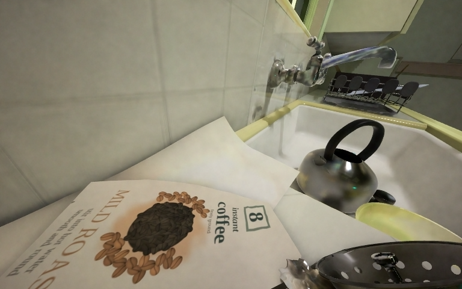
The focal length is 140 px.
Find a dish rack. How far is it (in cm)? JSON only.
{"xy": [386, 88], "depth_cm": 61.0}
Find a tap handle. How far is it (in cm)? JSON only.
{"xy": [313, 39], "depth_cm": 26.5}
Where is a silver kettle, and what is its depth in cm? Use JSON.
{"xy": [350, 177], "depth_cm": 33.8}
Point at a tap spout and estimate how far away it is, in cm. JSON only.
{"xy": [387, 55], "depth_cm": 32.7}
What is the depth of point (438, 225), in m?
0.278
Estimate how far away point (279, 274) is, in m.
0.090
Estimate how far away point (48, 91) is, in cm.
9.0
